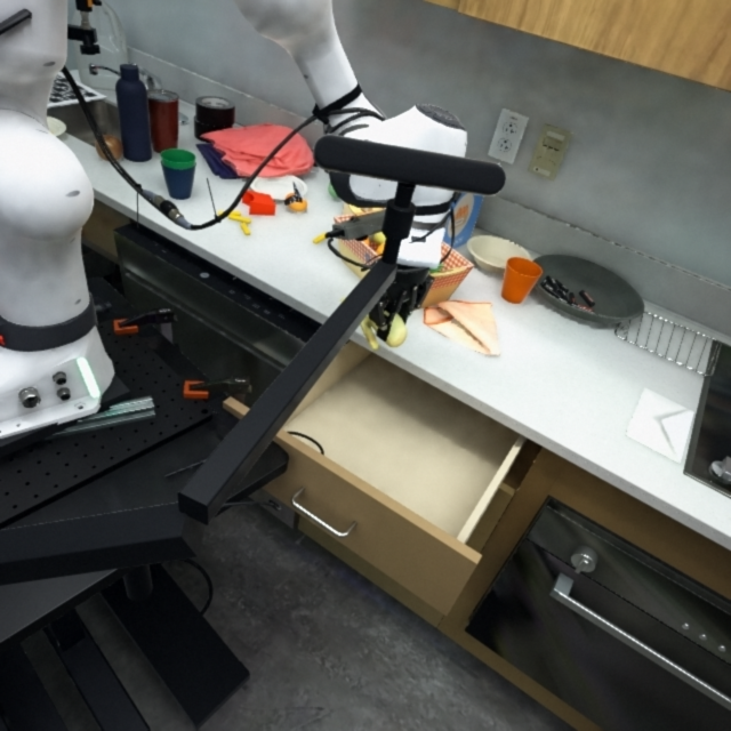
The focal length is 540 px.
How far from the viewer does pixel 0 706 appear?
40.53 inches

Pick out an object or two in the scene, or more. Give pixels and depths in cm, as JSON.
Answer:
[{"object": "black tape roll", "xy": [207, 111], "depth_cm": 155.4}, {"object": "dark grey round tray", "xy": [607, 300], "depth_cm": 129.7}, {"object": "orange cup", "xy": [525, 272], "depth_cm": 122.8}, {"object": "white paper square", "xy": [672, 420], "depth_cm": 99.4}, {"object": "dark blue bottle", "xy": [137, 125], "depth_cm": 137.2}, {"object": "peach cloth", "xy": [467, 327], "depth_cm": 108.4}]

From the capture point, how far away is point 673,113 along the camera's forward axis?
1135mm

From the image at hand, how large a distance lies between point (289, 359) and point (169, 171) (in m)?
0.534

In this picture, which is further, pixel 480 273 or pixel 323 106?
pixel 480 273

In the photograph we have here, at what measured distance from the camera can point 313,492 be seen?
2.875ft

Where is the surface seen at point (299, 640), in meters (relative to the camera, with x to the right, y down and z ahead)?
(-0.174, 0.729, 1.444)

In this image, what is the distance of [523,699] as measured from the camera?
4.687 ft

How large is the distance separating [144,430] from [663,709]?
43.85 inches

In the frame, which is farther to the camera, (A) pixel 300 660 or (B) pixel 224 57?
(B) pixel 224 57

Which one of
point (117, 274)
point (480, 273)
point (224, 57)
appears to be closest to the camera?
point (480, 273)

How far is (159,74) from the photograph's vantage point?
1.849 m

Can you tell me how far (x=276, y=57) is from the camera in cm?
158.4

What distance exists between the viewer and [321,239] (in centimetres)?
127.6

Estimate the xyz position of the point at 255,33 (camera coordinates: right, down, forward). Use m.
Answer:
(-0.321, -0.966, 1.586)

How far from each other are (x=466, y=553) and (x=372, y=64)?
1262 millimetres

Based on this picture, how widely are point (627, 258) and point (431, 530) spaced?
904 millimetres

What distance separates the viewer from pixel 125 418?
824mm
